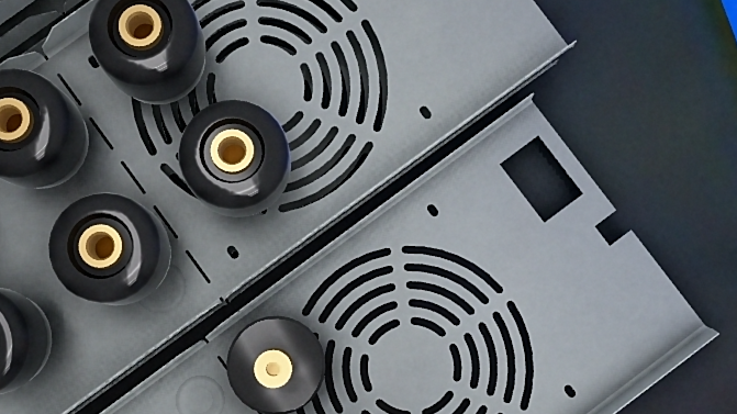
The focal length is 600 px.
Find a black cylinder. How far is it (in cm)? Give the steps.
Location: (158, 26)
Opposite edges: (100, 64), (196, 16)
Size in pixels = √((196 - 100)² + (64 - 16)²) = 107 px
Actual size ≈ 3.0 cm
Depth = focal length × actual size / size in pixels = 600 × 3.0 / 107 = 16.8 cm
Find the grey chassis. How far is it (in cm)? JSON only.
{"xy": [602, 329], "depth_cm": 21.0}
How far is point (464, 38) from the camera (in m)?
0.201
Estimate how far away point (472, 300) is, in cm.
21.0
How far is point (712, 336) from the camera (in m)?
0.201
